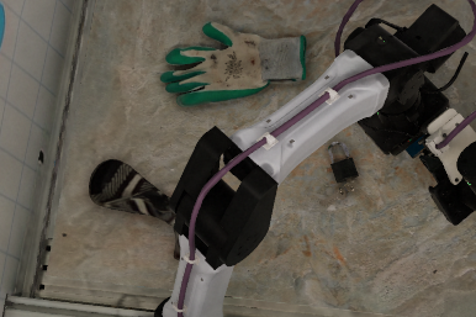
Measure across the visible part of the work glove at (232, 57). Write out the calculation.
Real size: about 11.6 cm
Opposite edges: (228, 27), (238, 99)
Apparent size = sqrt((238 - 228)^2 + (99 - 27)^2) = 73 px
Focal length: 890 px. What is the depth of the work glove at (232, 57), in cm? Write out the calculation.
Depth = focal length * real size / apparent size = 890 * 11.6 / 73 = 141.4 cm
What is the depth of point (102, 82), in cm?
144.5
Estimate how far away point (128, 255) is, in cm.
133.2
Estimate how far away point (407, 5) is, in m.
1.324
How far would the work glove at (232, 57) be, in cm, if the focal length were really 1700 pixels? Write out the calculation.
Depth = focal length * real size / apparent size = 1700 * 11.6 / 73 = 270.1 cm
